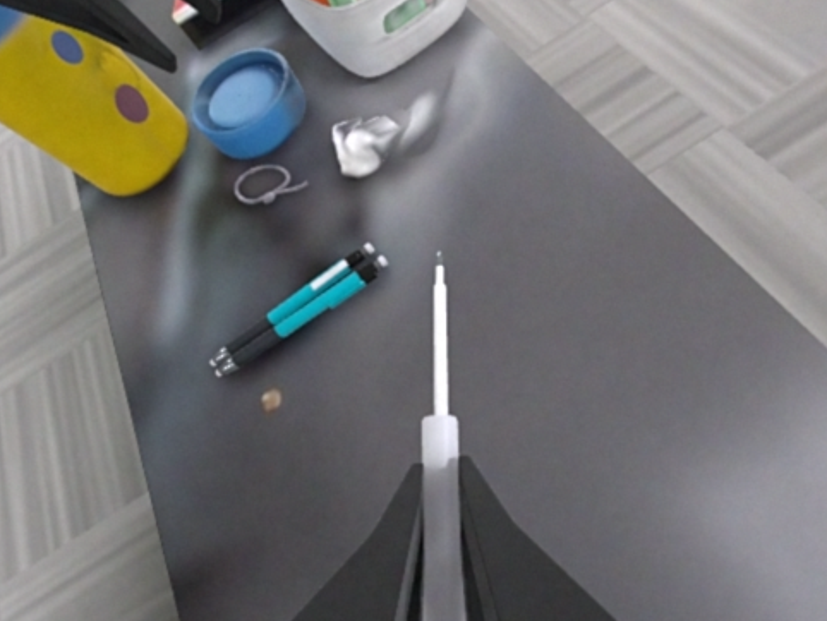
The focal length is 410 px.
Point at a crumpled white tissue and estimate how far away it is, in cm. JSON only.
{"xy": [368, 143], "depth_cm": 30.1}
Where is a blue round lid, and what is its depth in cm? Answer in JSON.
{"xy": [256, 79], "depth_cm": 34.7}
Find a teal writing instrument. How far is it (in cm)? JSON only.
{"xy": [354, 261], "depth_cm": 28.7}
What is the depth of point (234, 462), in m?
0.271
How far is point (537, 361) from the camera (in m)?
0.247
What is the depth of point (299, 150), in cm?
34.6
